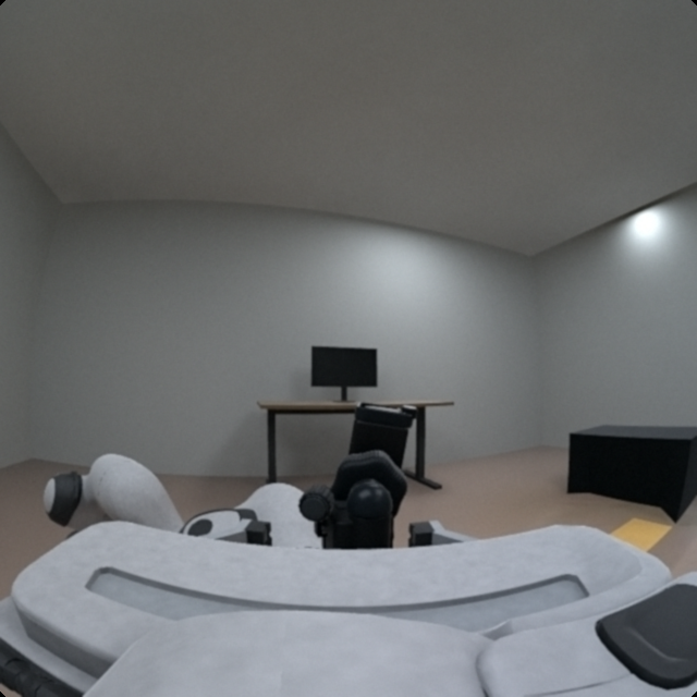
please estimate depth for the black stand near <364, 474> Roughly 179 mm
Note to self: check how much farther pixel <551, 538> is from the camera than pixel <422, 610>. Roughly 25 mm
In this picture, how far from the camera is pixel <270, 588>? Roughly 77 mm
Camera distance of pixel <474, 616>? Roughly 63 mm
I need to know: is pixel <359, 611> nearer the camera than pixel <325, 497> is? Yes
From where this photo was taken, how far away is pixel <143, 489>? Roughly 409 mm
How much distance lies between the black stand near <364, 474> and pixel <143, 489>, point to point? Roughly 415 mm
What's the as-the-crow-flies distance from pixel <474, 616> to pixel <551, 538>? Roughly 52 mm
